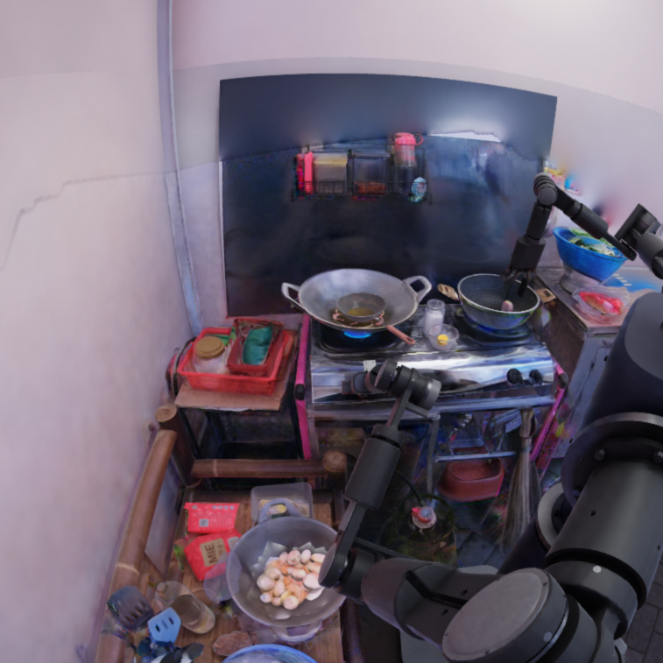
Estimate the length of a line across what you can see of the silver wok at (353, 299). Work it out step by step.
True size ≈ 37.9 cm
Edges: (281, 293), (418, 306)
Apparent size = √((418 − 281)² + (306 − 293)²) = 138 px
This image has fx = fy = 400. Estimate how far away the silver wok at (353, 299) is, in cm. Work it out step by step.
Depth = focal length × true size ÷ apparent size = 400 × 37.9 ÷ 138 = 109.9 cm
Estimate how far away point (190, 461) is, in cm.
104.5
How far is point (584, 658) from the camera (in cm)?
17.1
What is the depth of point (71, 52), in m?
0.526
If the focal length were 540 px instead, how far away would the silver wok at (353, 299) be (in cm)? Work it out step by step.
Depth = focal length × true size ÷ apparent size = 540 × 37.9 ÷ 138 = 148.3 cm
